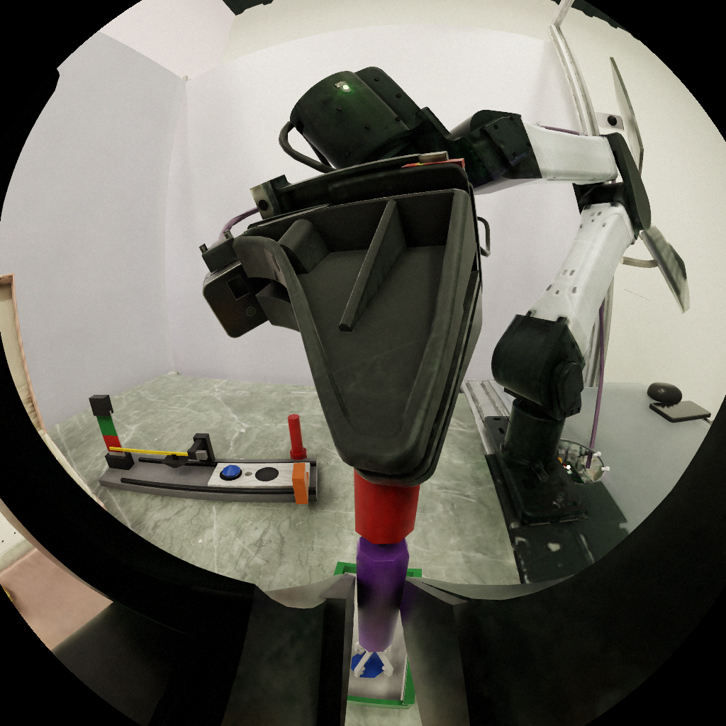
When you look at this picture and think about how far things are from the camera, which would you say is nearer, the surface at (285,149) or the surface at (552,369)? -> the surface at (285,149)
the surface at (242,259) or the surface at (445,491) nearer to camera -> the surface at (242,259)
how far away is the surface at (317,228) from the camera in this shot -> 0.101m
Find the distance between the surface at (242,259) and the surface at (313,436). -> 0.287m
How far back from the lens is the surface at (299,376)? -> 0.641m
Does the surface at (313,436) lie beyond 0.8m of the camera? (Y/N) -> N
